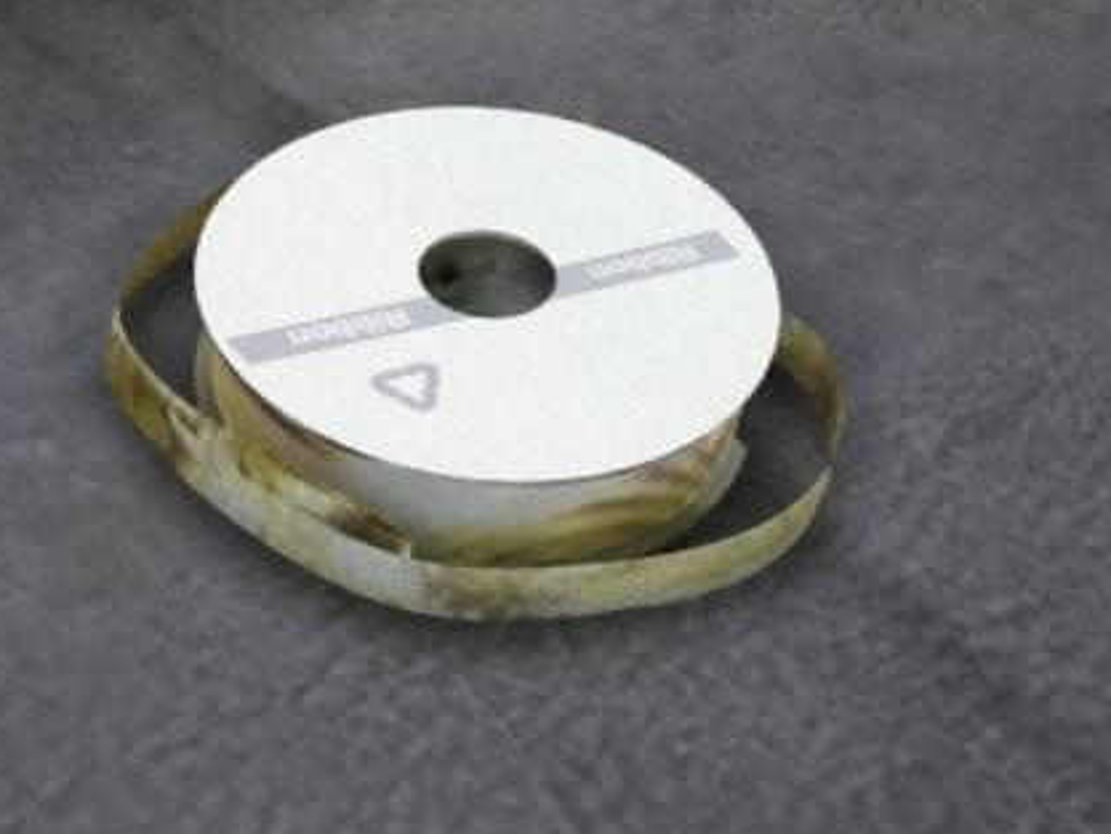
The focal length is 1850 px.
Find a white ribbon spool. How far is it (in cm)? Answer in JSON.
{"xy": [520, 299], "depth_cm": 28.0}
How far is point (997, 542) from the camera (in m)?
0.256
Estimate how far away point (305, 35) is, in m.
0.339
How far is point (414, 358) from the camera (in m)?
0.249
